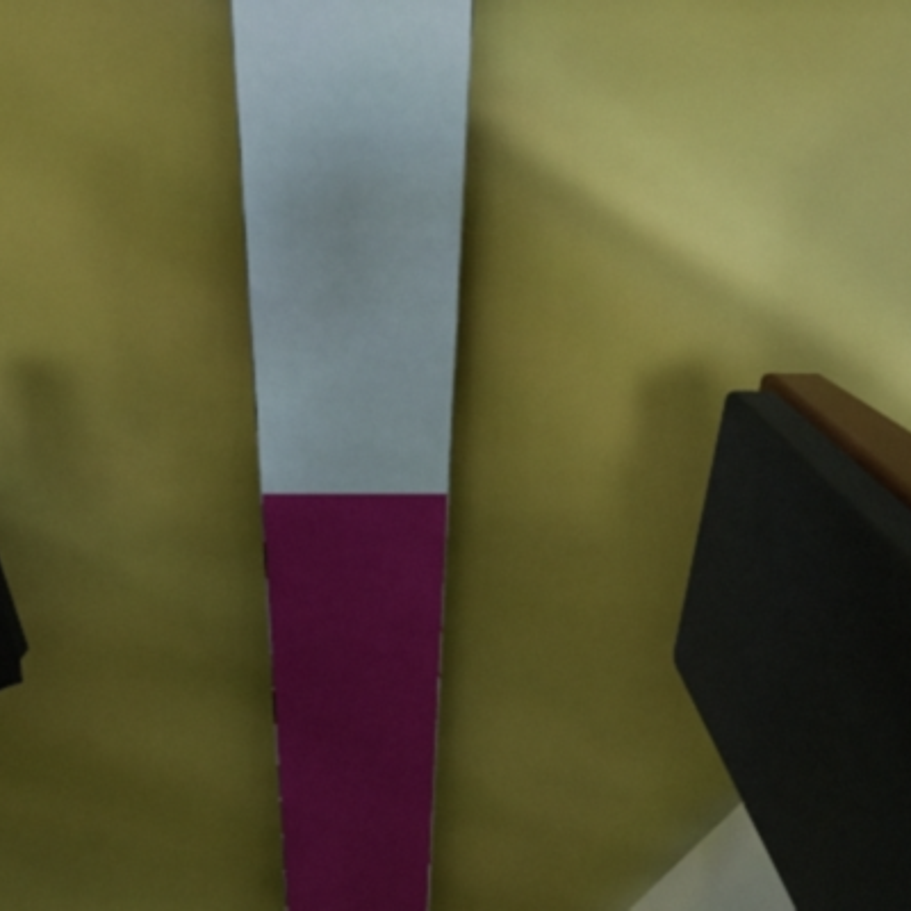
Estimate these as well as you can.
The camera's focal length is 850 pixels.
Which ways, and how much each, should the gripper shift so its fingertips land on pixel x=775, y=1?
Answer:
0.04 meters to the right, 0.04 meters up and 0.02 meters forward
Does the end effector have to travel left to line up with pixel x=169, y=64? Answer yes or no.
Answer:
yes
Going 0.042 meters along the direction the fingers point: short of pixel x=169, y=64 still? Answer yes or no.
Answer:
no
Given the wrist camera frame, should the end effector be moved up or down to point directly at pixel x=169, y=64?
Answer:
up
